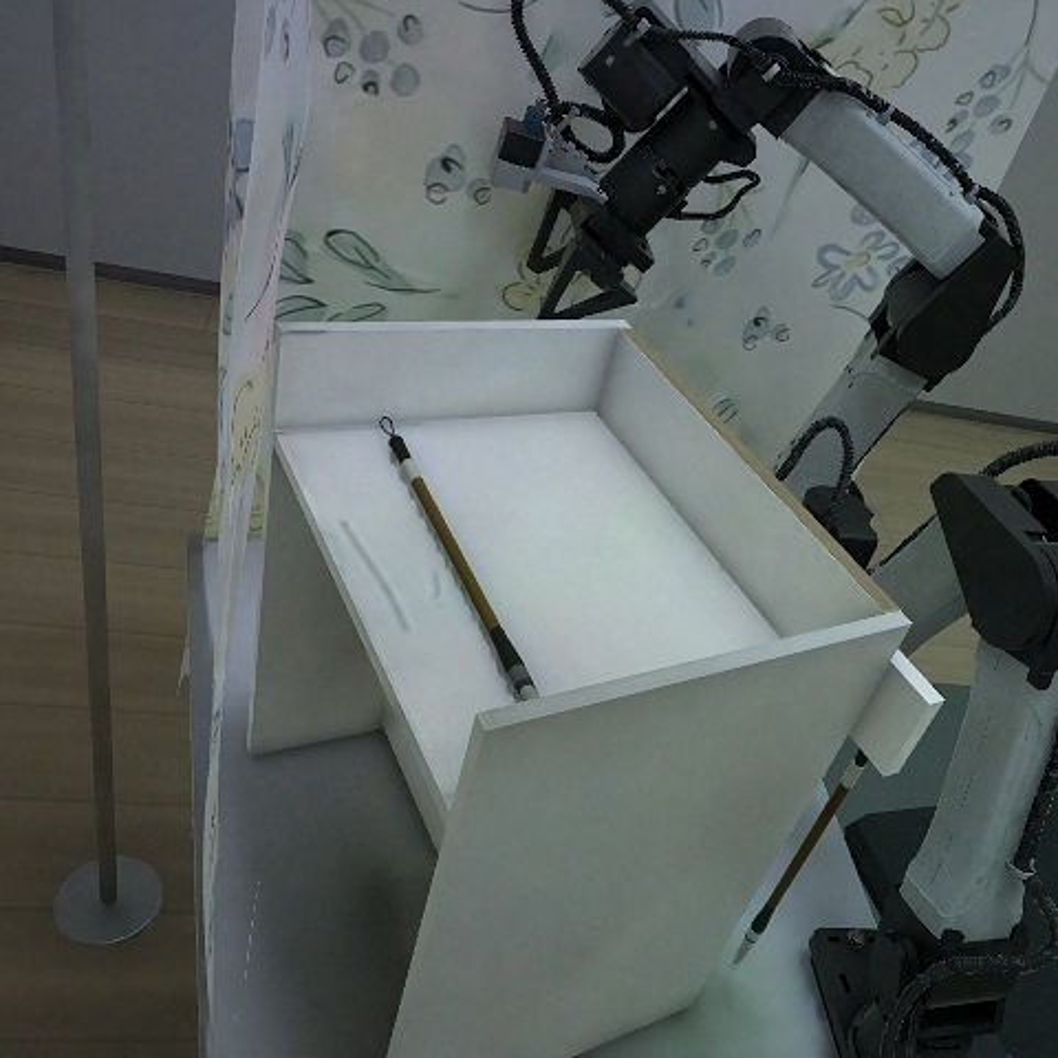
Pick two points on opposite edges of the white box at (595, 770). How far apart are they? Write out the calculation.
Real span ≈ 49.3 cm
Edge pixels: (595, 320), (595, 1046)
Apparent span = 1046 - 320 = 726 px
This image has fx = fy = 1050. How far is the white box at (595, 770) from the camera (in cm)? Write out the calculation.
Depth = focal length · real span / apparent span = 1050 · 49.3 / 726 = 71.3 cm
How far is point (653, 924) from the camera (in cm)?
63.5
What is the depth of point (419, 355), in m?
0.67
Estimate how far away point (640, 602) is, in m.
0.61
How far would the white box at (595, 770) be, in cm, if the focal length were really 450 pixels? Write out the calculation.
Depth = focal length · real span / apparent span = 450 · 49.3 / 726 = 30.6 cm
